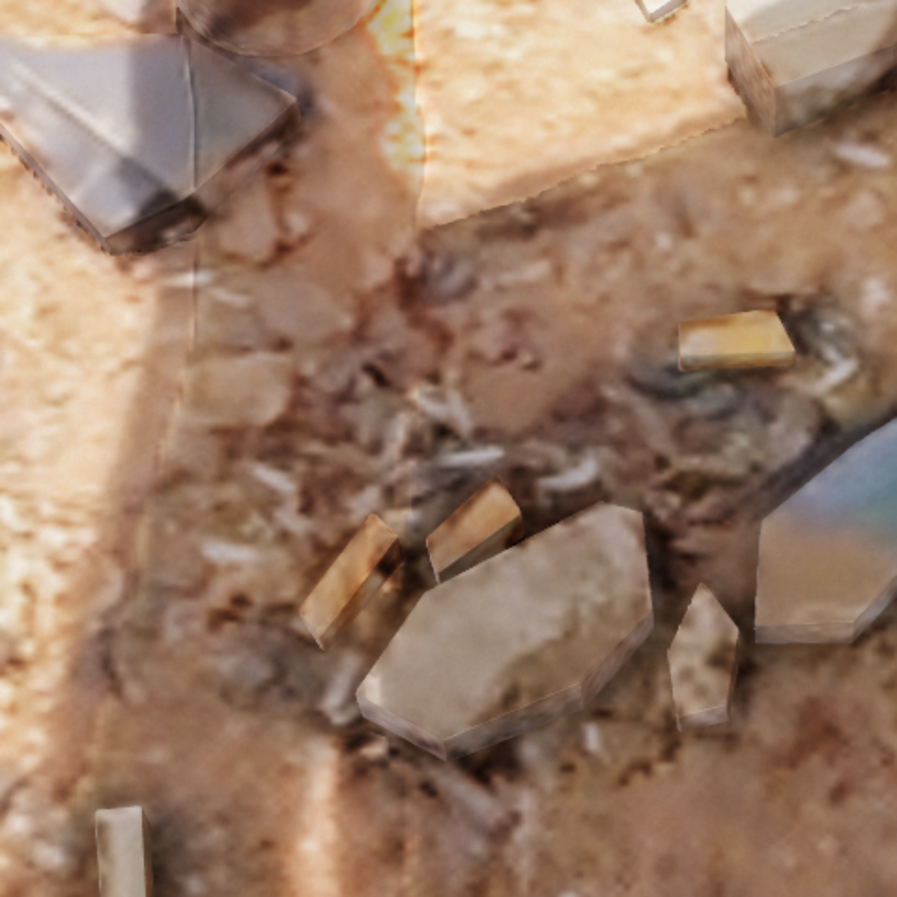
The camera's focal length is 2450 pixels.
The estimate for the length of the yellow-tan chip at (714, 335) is 2.2 centimetres.
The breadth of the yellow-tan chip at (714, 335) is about 1.1 centimetres.
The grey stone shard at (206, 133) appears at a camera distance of 50.7 centimetres.
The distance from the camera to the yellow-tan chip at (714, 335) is 48.8 centimetres.
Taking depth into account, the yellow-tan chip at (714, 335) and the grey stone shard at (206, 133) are 11.4 centimetres apart.
